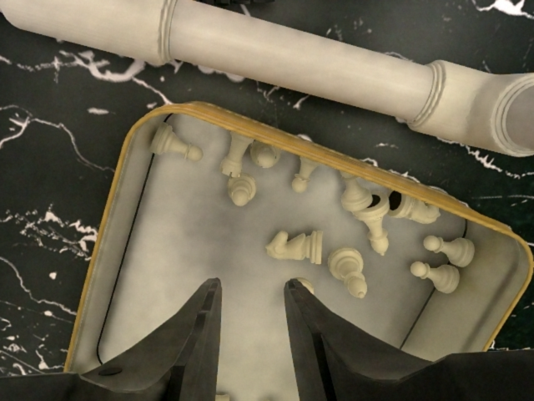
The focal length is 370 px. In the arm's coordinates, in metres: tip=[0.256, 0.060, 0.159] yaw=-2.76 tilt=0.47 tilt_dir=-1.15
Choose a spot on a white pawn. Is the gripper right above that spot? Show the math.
White pawn: pixel (236, 188)
Spot straight below the gripper: (252, 213)
Error right in the image ≈ -0.007 m
Error up in the image ≈ 0.019 m
Image right, in the arm's axes = (cos(yaw), sin(yaw)) = (cos(-2.76), sin(-2.76)) = (-0.928, -0.372)
Image up, in the arm's axes = (-sin(yaw), cos(yaw)) = (0.372, -0.928)
Move = error right × image right + error up × image up = -0.007 × (-0.928, -0.372) + 0.019 × (0.372, -0.928) = (0.014, -0.015) m
Goal = tip + move = (0.256, 0.060) + (0.014, -0.015) = (0.270, 0.045) m
Distance to move = √(0.014² + (-0.015)²) = 0.021 m
Lined up (within 0.02 m)? 0.021 ≥ 0.02, so no
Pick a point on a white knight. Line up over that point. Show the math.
White knight: pixel (294, 249)
Spot straight below the gripper: (252, 213)
Error right in the image ≈ 0.022 m
Error up in the image ≈ -0.017 m
Image right, in the arm's axes = (cos(yaw), sin(yaw)) = (cos(-2.76), sin(-2.76)) = (-0.928, -0.372)
Image up, in the arm's axes = (-sin(yaw), cos(yaw)) = (0.372, -0.928)
Move = error right × image right + error up × image up = 0.022 × (-0.928, -0.372) + (-0.017) × (0.372, -0.928) = (-0.027, 0.008) m
Goal = tip + move = (0.256, 0.060) + (-0.027, 0.008) = (0.229, 0.068) m
Distance to move = √((-0.027)² + 0.008²) = 0.028 m
Lined up already (within 0.02 m)? 0.028 ≥ 0.02, so no
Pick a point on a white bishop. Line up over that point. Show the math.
White bishop: pixel (375, 220)
Spot straight below the gripper: (252, 213)
Error right in the image ≈ 0.065 m
Error up in the image ≈ 0.000 m
Image right, in the arm's axes = (cos(yaw), sin(yaw)) = (cos(-2.76), sin(-2.76)) = (-0.928, -0.372)
Image up, in the arm's axes = (-sin(yaw), cos(yaw)) = (0.372, -0.928)
Move = error right × image right + error up × image up = 0.065 × (-0.928, -0.372) + 0.000 × (0.372, -0.928) = (-0.060, -0.024) m
Goal = tip + move = (0.256, 0.060) + (-0.060, -0.024) = (0.196, 0.036) m
Distance to move = √((-0.060)² + (-0.024)²) = 0.065 m
Lined up already (within 0.02 m)? 0.065 ≥ 0.02, so no
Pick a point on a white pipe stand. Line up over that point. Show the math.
White pipe stand: pixel (464, 99)
Spot straight below the gripper: (252, 213)
Error right in the image ≈ 0.095 m
Error up in the image ≈ 0.061 m
Image right, in the arm's axes = (cos(yaw), sin(yaw)) = (cos(-2.76), sin(-2.76)) = (-0.928, -0.372)
Image up, in the arm's axes = (-sin(yaw), cos(yaw)) = (0.372, -0.928)
Move = error right × image right + error up × image up = 0.095 × (-0.928, -0.372) + 0.061 × (0.372, -0.928) = (-0.065, -0.092) m
Goal = tip + move = (0.256, 0.060) + (-0.065, -0.092) = (0.191, -0.032) m
Distance to move = √((-0.065)² + (-0.092)²) = 0.113 m
Lined up already (within 0.02 m)? 0.113 ≥ 0.02, so no
